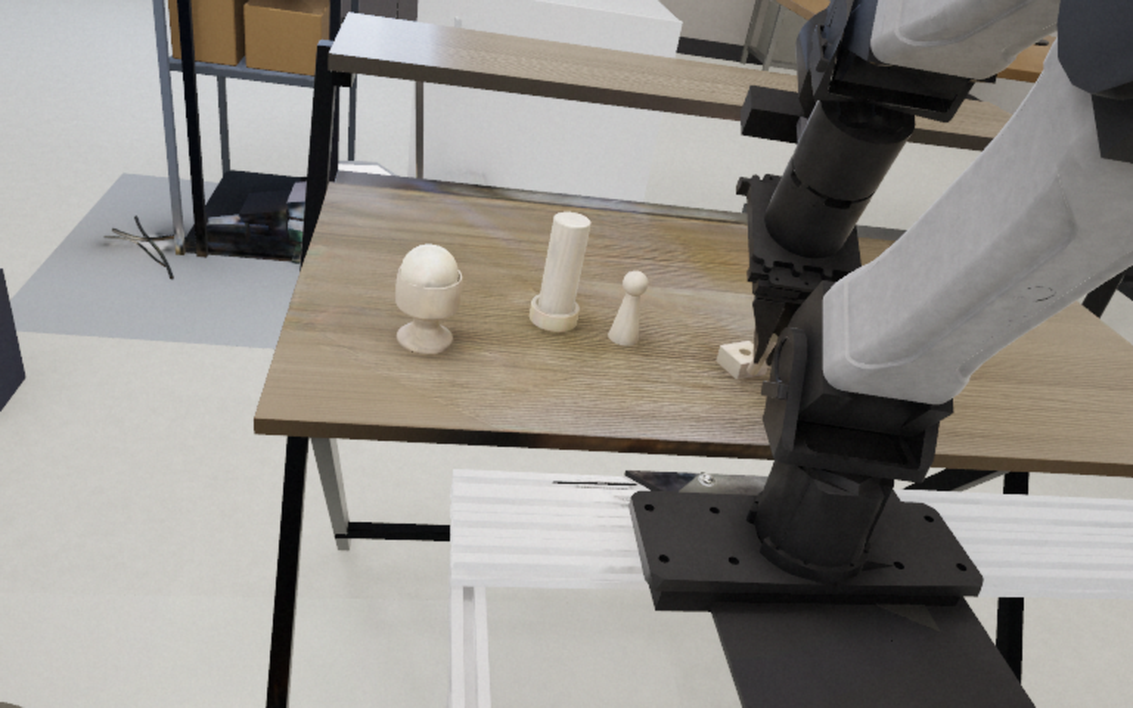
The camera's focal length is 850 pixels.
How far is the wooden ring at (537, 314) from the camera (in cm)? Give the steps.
Physical size: about 3.9 cm
Edges: (529, 310), (577, 320)
Size in the image = sqrt((577 - 529)^2 + (320 - 310)^2) = 49 px
Distance = focal length * physical size / size in the image = 850 * 3.9 / 49 = 67.7 cm
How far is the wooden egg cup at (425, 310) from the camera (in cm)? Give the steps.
Physical size: about 3.8 cm
Edges: (401, 309), (454, 313)
Size in the image = sqrt((454 - 401)^2 + (313 - 309)^2) = 53 px
Distance = focal length * physical size / size in the image = 850 * 3.8 / 53 = 60.9 cm
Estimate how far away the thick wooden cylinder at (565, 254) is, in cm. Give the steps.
Physical size: about 8.1 cm
Edges: (555, 313), (573, 212)
Size in the image = sqrt((573 - 555)^2 + (313 - 212)^2) = 103 px
Distance = focal length * physical size / size in the image = 850 * 8.1 / 103 = 66.8 cm
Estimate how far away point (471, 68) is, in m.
0.815
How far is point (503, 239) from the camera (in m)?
0.817
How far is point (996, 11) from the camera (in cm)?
33.7
